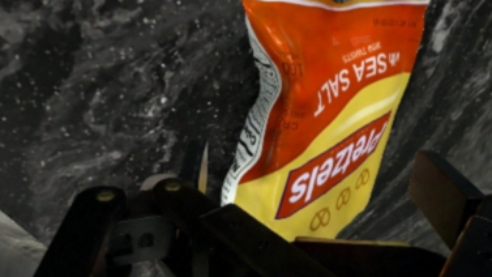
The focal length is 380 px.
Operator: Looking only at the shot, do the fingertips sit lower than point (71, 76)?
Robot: Yes.
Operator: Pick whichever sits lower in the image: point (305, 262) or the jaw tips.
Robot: In the image, point (305, 262) appears lower than the jaw tips.
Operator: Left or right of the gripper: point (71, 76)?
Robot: It's left for point (71, 76).
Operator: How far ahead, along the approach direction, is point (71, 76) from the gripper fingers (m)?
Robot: I'd say 0.013 meters.
